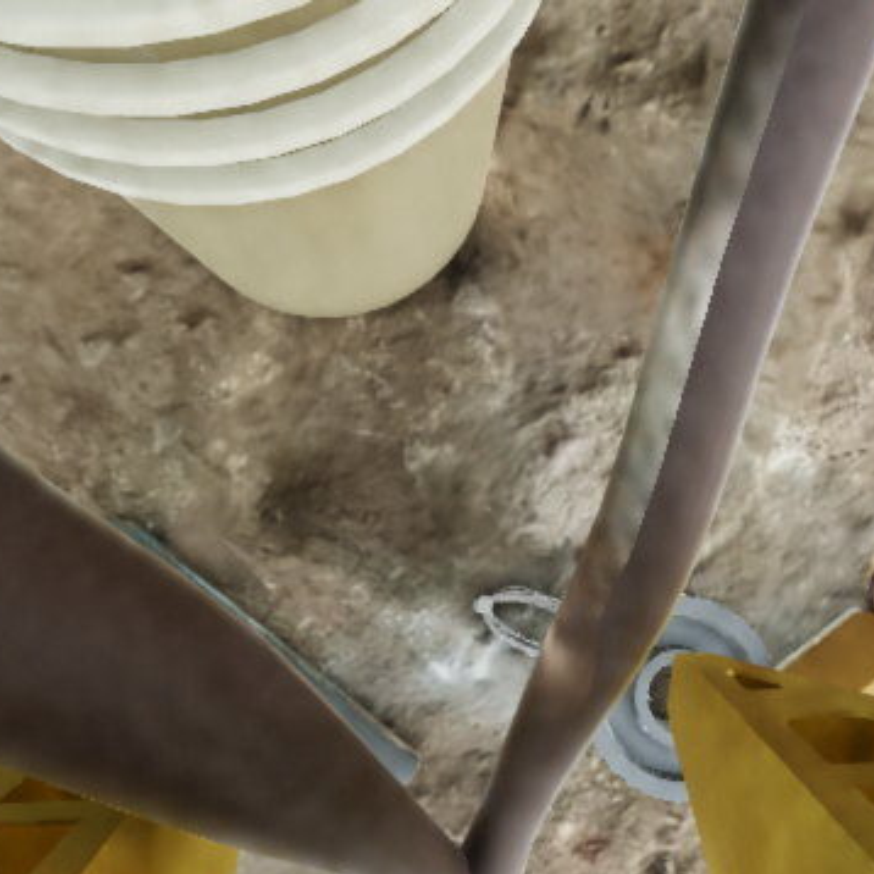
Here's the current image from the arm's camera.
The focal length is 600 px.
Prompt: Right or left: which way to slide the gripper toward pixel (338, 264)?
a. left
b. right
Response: a

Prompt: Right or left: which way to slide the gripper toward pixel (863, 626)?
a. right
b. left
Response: a

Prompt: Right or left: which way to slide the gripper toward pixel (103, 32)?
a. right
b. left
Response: b

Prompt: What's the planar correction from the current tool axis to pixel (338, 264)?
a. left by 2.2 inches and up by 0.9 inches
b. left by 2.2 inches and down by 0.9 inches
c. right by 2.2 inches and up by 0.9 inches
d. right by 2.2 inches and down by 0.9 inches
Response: a

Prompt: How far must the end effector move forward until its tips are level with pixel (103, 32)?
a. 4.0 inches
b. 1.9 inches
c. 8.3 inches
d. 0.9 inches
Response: a

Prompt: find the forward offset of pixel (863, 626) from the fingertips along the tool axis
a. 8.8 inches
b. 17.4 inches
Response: a

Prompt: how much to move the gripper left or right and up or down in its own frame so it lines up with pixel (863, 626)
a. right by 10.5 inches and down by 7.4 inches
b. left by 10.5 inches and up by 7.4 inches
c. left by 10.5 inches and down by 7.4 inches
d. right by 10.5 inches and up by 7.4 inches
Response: a

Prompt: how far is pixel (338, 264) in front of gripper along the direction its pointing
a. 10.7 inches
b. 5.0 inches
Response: a

